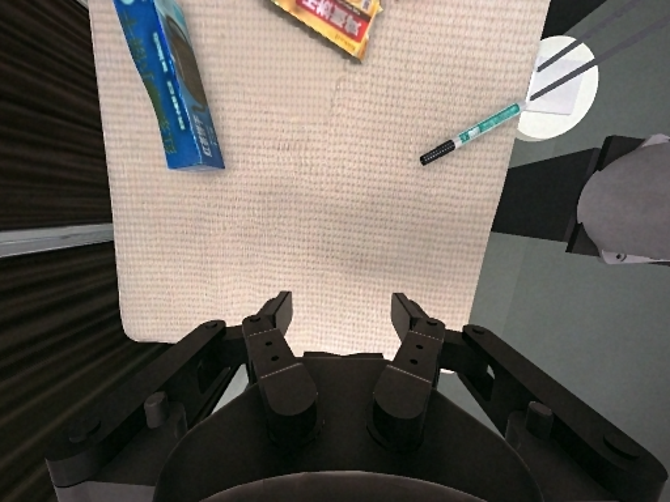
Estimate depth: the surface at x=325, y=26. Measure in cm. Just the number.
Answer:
26.2
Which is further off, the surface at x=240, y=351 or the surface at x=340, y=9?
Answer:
surface at x=340, y=9
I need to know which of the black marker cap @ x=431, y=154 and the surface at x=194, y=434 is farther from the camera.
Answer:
black marker cap @ x=431, y=154
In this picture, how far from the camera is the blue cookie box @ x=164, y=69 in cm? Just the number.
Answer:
24.6
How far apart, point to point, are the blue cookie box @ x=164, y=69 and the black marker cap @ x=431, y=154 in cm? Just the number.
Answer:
34.7
